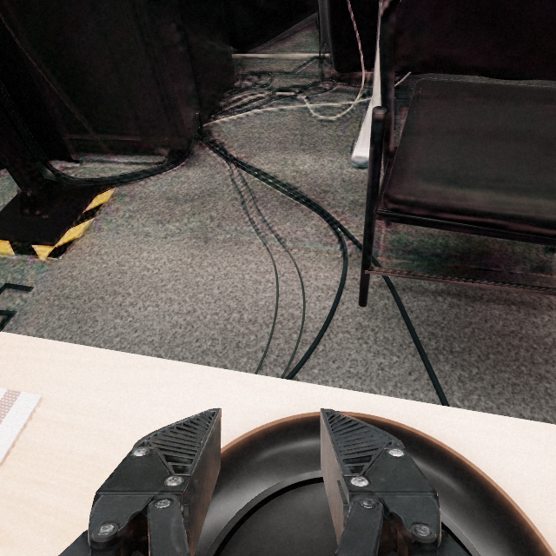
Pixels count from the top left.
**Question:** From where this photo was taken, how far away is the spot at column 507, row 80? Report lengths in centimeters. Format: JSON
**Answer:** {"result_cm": 161.9}

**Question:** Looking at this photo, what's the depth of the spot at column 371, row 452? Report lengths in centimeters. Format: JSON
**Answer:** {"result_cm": 13.8}

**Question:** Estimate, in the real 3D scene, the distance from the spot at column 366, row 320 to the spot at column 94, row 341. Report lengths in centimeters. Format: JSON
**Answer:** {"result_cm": 65.0}

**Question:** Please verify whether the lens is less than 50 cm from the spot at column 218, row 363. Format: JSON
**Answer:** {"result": false}

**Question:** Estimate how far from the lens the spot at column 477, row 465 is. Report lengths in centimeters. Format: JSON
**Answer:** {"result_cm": 21.8}

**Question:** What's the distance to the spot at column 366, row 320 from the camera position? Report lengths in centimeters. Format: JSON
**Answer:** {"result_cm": 95.8}

